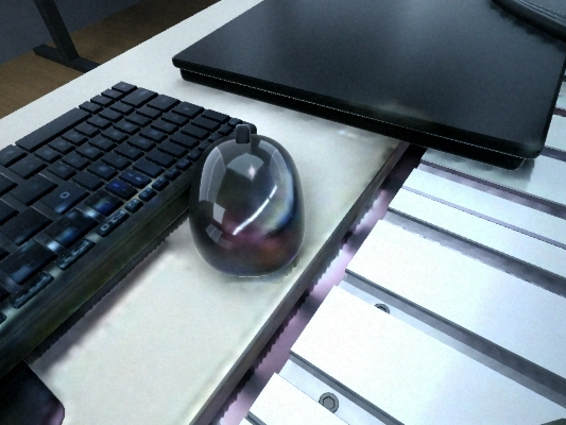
How far from the camera would you say the mouse at [266, 203] is, in inches?
That's 5.4 inches.

Camera-to-spot at [530, 360] range, in inches?
Roughly 4.9 inches.

farther from camera: the spot at [402, 323] or the spot at [513, 3]?
The spot at [513, 3] is further.

Estimate the distance between the camera and the spot at [254, 305]. (Unit: inches)
Maybe 5.5 inches.

